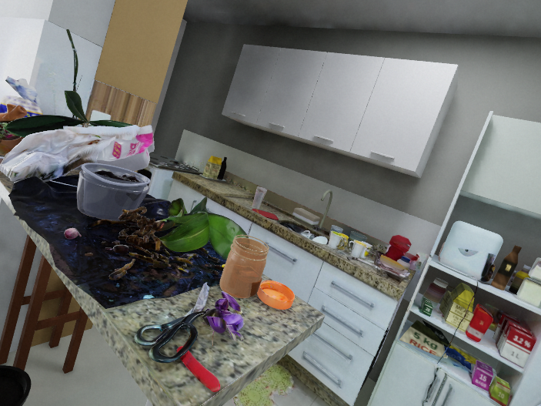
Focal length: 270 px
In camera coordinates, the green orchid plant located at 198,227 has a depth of 26 inches.
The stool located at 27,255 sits 53 inches from the camera.
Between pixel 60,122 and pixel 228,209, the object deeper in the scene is pixel 228,209.
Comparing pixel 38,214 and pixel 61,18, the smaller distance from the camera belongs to pixel 38,214.
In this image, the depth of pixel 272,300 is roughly 21 inches.
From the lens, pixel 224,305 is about 17 inches away.
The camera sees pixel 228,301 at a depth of 18 inches.
